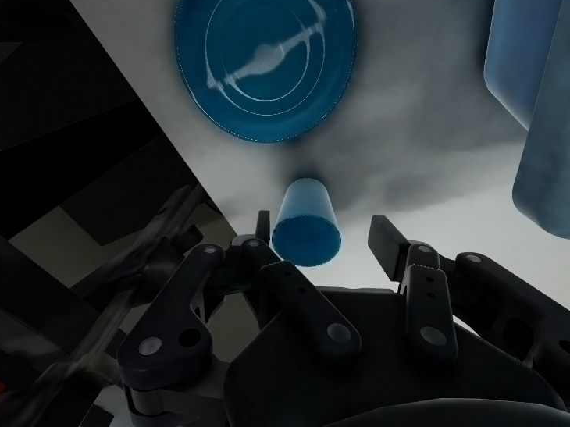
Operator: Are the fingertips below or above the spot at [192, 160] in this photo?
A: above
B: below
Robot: B
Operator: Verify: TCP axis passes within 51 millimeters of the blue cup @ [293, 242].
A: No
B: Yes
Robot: B
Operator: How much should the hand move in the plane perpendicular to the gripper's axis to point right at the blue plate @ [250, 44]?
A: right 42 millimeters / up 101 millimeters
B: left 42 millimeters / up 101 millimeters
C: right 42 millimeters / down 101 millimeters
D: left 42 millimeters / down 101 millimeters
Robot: B
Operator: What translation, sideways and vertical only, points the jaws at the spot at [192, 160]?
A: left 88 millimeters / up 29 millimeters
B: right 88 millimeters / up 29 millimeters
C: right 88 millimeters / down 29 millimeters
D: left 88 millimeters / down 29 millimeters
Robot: A
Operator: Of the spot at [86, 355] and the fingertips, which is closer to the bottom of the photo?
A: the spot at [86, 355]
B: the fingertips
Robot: A
